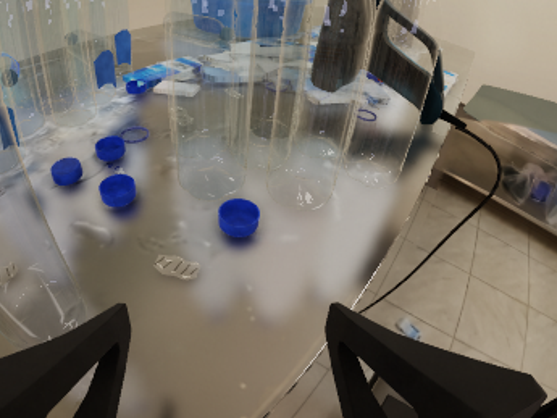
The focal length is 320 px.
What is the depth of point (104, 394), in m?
0.08
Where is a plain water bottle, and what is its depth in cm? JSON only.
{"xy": [68, 5], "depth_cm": 26.4}
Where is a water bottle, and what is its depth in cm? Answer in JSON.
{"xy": [328, 104], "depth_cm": 18.8}
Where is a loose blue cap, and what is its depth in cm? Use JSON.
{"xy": [246, 215], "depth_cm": 23.7}
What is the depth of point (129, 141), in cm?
31.3
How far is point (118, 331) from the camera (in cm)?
9.1
